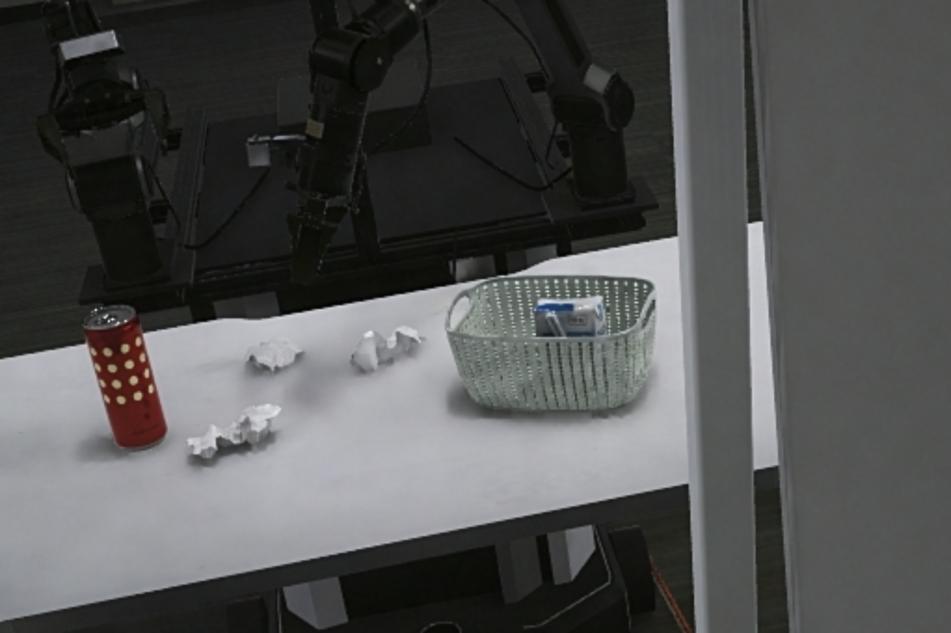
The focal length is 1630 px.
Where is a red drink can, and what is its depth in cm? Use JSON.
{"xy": [131, 360], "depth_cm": 168.4}
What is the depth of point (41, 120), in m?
1.891
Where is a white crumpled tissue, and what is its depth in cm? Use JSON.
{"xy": [257, 354], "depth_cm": 187.1}
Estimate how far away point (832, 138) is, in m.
0.668
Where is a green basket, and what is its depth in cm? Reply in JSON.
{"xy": [505, 367], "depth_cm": 167.8}
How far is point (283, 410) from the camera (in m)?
1.780
